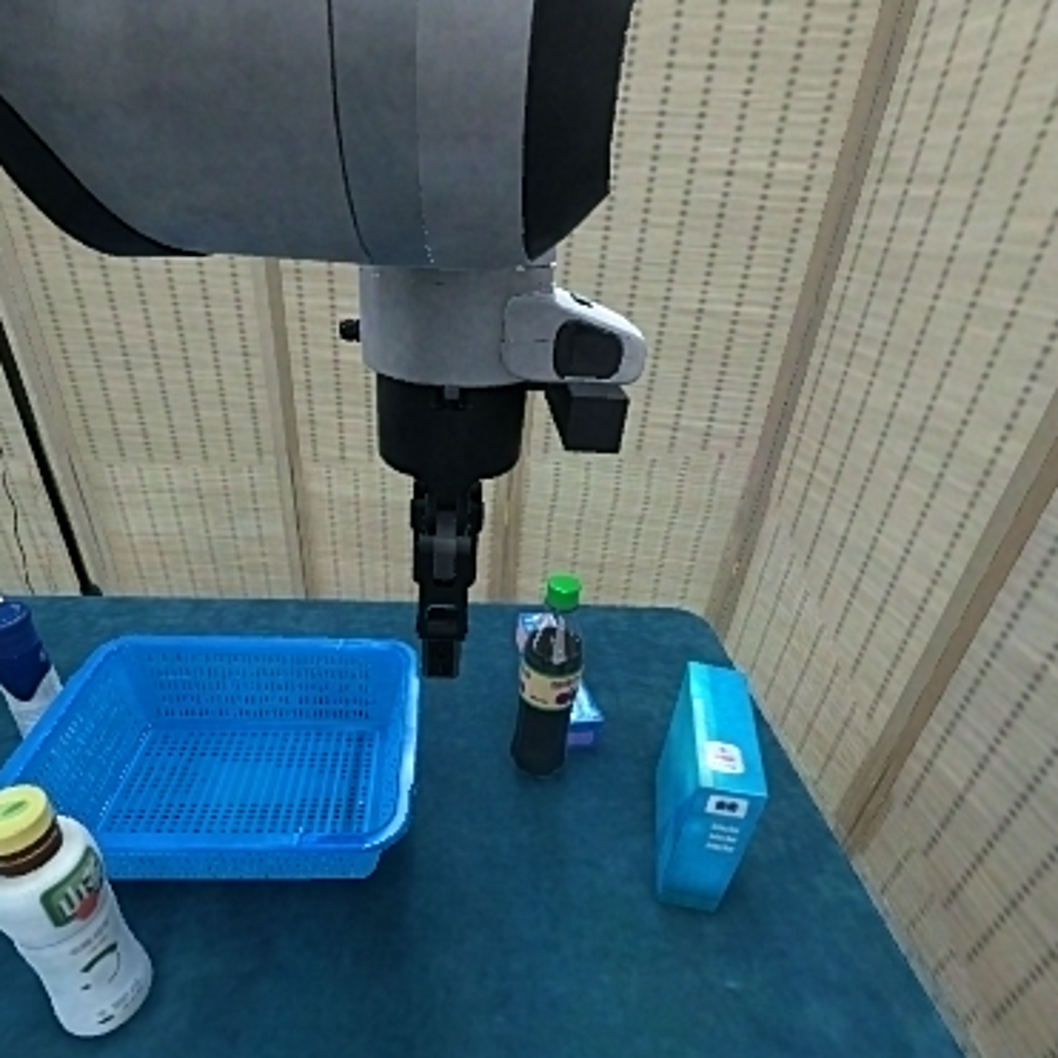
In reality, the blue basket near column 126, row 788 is thirty-six centimetres wide.
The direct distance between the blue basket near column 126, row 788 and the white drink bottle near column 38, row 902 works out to twenty-nine centimetres.
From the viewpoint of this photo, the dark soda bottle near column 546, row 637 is fifty-nine centimetres away.
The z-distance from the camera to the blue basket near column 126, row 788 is sixty-five centimetres.
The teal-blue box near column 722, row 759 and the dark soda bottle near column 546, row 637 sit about eighteen centimetres from each other.
